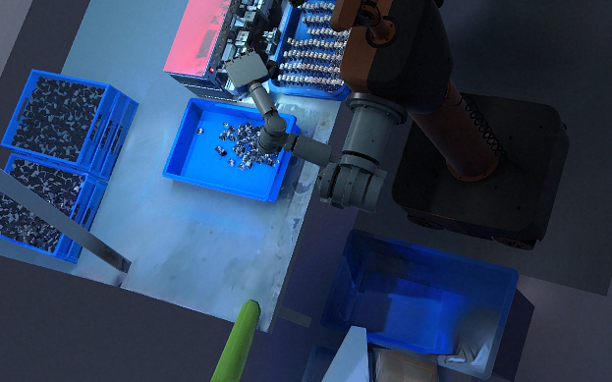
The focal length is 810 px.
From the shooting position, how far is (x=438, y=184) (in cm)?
288.6

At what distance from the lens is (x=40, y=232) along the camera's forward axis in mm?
2890

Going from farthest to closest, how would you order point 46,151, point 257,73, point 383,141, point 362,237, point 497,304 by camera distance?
point 46,151
point 362,237
point 497,304
point 257,73
point 383,141

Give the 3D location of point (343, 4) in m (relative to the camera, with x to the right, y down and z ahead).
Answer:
(0.088, -0.439, 1.912)

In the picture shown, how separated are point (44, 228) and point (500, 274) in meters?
1.585

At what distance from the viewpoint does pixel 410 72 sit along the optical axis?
79.33 inches

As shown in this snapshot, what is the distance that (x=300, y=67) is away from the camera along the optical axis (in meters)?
2.700

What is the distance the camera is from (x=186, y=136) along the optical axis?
9.273 feet

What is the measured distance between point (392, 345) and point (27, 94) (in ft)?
5.381

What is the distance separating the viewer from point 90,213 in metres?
2.923

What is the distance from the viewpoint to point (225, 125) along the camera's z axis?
9.159 feet

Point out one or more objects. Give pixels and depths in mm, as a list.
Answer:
- blue bin (470,320): 2603 mm

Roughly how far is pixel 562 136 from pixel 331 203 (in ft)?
3.252

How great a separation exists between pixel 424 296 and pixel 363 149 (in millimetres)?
828

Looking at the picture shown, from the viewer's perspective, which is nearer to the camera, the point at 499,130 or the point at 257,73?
the point at 257,73

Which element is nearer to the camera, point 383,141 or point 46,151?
point 383,141

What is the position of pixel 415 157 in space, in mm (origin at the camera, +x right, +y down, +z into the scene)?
(397, -121, 2956)

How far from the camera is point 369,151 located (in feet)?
6.710
